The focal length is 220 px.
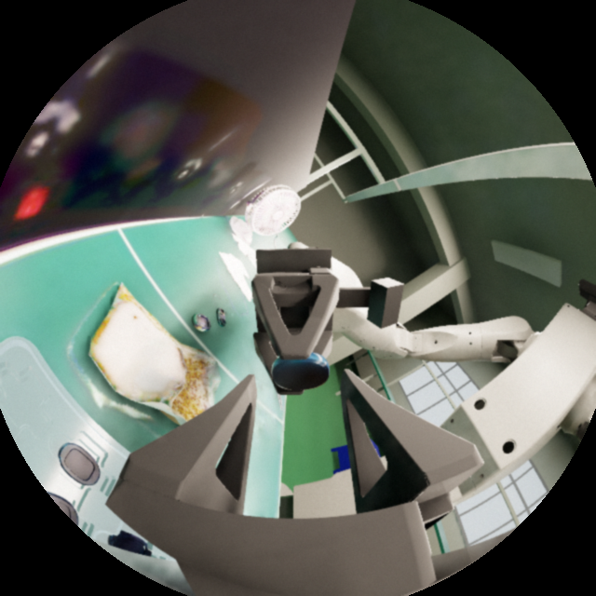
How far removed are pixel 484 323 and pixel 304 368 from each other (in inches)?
26.11

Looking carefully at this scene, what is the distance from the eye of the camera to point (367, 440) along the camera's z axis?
0.080 meters

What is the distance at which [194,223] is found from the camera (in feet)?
1.345

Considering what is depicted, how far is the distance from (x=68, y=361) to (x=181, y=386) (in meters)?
0.098

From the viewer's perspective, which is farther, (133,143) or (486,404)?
(486,404)

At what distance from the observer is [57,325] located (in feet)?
0.310

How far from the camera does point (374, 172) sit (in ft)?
3.758

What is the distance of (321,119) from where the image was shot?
0.305 m

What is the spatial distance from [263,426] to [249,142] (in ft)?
1.328

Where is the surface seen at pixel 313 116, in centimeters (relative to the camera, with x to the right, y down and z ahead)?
(2.6, -30.2, 27.7)

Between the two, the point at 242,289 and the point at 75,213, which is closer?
the point at 75,213

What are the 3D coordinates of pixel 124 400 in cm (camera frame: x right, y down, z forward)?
(-14.2, 8.4, 12.5)

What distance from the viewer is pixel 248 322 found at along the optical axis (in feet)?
1.336

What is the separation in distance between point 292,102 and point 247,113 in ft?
0.234

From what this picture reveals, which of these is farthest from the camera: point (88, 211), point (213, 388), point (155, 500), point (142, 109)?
point (213, 388)

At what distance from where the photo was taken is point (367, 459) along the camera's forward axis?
0.241 ft

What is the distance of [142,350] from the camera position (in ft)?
0.452
